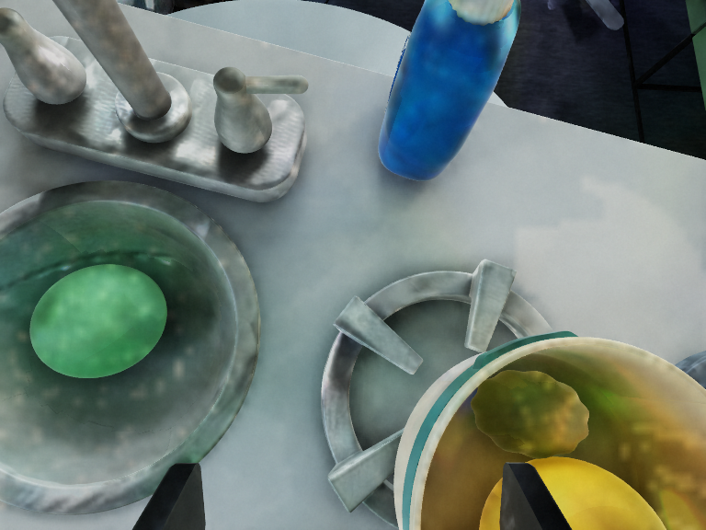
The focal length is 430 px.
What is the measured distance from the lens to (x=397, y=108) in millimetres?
196

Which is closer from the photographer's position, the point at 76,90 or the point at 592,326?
the point at 76,90

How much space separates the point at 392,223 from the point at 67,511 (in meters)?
0.213

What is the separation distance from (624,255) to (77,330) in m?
0.304

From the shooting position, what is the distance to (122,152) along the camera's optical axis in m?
0.225

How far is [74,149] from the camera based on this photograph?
0.755 ft

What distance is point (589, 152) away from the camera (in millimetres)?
266

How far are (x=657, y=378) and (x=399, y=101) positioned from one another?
15.1 centimetres

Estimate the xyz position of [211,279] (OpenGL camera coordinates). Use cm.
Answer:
(-8.7, -0.9, -26.7)

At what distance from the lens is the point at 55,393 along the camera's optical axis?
25.6 cm

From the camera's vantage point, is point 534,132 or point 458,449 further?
point 534,132

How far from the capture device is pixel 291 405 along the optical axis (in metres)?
0.222

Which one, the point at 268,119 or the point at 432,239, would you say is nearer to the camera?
the point at 268,119

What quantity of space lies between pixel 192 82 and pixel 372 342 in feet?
0.559

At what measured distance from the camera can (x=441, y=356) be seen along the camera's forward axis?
23.3cm

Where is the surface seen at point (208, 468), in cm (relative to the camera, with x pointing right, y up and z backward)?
(-7.1, -10.0, -21.3)

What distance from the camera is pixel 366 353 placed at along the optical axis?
0.230m
